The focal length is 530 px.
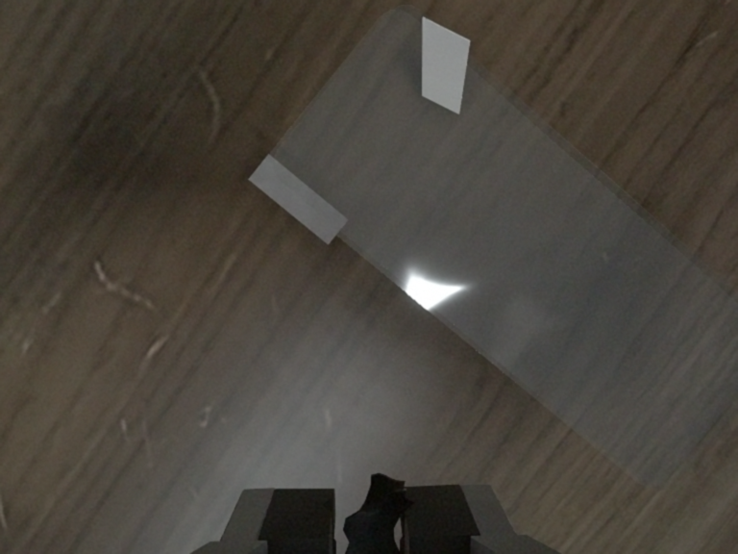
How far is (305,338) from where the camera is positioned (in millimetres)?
154

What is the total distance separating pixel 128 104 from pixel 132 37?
18 mm

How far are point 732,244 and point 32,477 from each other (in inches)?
8.48

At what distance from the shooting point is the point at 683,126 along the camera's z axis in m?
0.155

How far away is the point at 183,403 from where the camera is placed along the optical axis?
0.154 m

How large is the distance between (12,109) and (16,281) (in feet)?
0.154

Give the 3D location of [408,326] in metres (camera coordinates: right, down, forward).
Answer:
(0.012, 0.014, 0.155)

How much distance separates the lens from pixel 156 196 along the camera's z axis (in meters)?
0.149

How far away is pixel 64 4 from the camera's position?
0.472 ft

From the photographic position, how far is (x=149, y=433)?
6.07 inches

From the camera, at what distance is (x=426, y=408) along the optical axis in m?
0.158

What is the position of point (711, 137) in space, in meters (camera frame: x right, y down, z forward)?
(0.100, -0.041, 0.155)

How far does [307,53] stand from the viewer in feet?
0.485

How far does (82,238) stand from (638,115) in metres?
0.162
